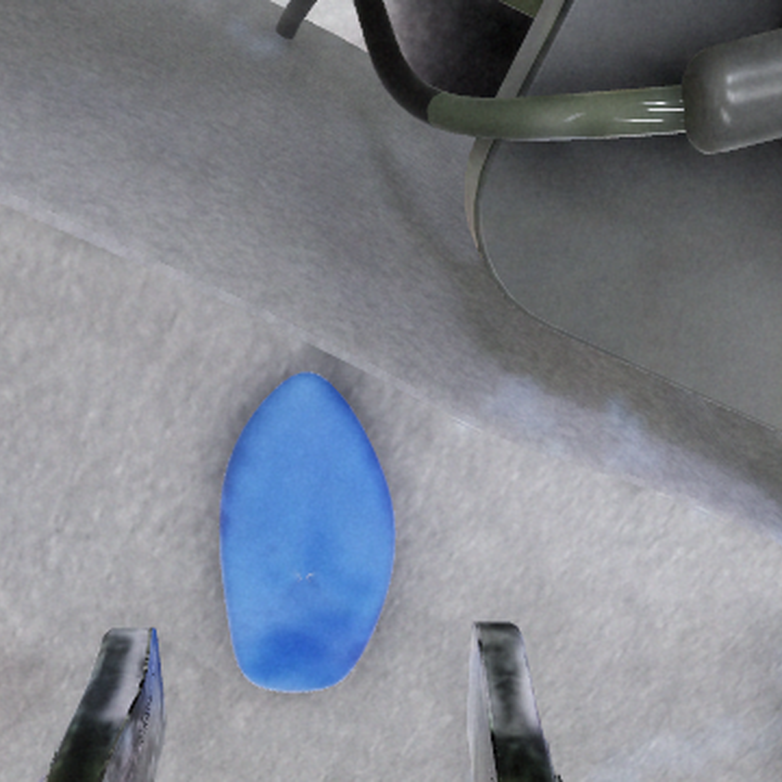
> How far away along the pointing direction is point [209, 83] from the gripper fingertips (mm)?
112 millimetres
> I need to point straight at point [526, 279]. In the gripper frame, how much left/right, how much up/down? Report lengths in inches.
right: 1.4 inches, up: 2.0 inches
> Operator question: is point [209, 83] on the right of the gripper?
no
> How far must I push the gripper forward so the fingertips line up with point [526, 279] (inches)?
1.5 inches
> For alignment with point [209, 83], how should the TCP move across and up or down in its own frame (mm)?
left: 27 millimetres, up: 72 millimetres
